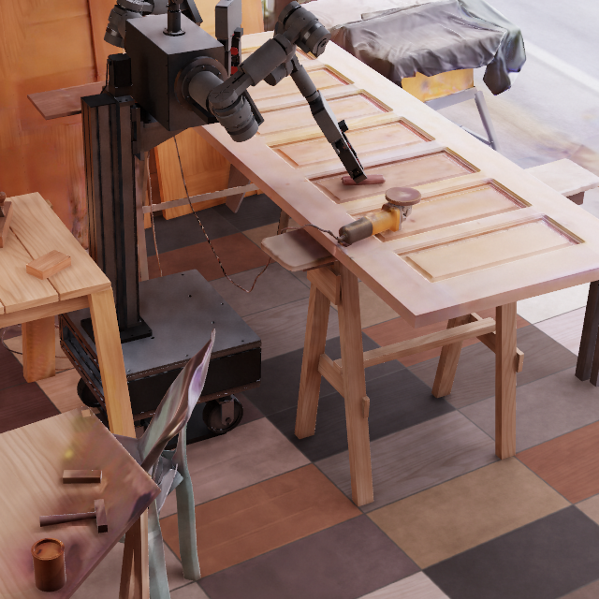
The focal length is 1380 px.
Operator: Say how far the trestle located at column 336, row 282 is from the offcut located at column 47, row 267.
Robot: 0.86 m
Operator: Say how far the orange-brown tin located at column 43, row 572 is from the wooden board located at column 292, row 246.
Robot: 1.41 m
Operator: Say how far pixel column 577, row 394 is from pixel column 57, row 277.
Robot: 1.98 m
